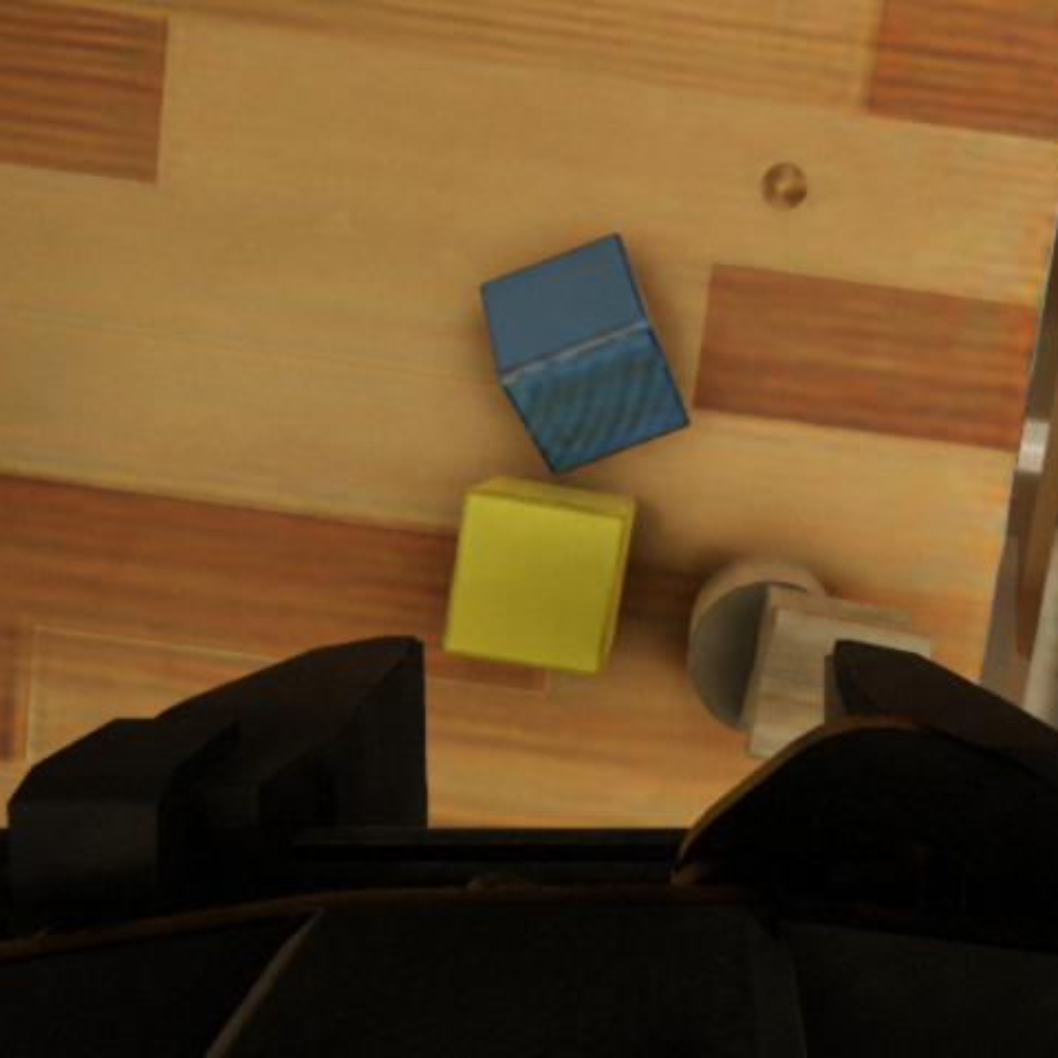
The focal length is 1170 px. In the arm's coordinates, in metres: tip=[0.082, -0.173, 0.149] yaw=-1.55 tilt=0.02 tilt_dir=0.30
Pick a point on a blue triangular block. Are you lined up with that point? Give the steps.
Blue triangular block: at (587, 327)
Where the gripper would land: (661, 572)
Gap right in the picture ~ -0.012 m
Gap up in the picture ~ 0.047 m
Picture right, in the arm's axes = (cos(yaw), sin(yaw)) = (cos(-1.55), sin(-1.55)) = (0.021, -1.000)
Picture up, in the arm's axes = (-sin(yaw), cos(yaw)) = (1.000, 0.021)
Move = gap right * picture right + gap up * picture up = -0.012 * (0.021, -1.000) + 0.047 * (1.000, 0.021) = (0.047, 0.013) m
Target = tip + move = (0.082, -0.173) + (0.047, 0.013) = (0.129, -0.160) m
Length of the move = sqrt(0.047**2 + 0.013**2) = 0.049 m
Lined up (within 0.02 m)? 0.049 >= 0.02, so no
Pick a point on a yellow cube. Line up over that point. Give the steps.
Yellow cube: at (563, 605)
Where the gripper would land: (661, 572)
Gap right in the picture ~ -0.016 m
Gap up in the picture ~ -0.001 m
Picture right, in the arm's axes = (cos(yaw), sin(yaw)) = (cos(-1.55), sin(-1.55)) = (0.021, -1.000)
Picture up, in the arm's axes = (-sin(yaw), cos(yaw)) = (1.000, 0.021)
Move = gap right * picture right + gap up * picture up = -0.016 * (0.021, -1.000) + (-0.001) * (1.000, 0.021) = (-0.001, 0.016) m
Target = tip + move = (0.082, -0.173) + (-0.001, 0.016) = (0.081, -0.157) m
Length of the move = sqrt((-0.001)**2 + 0.016**2) = 0.016 m
Lined up already (within 0.02 m)? 0.016 < 0.02, so yes
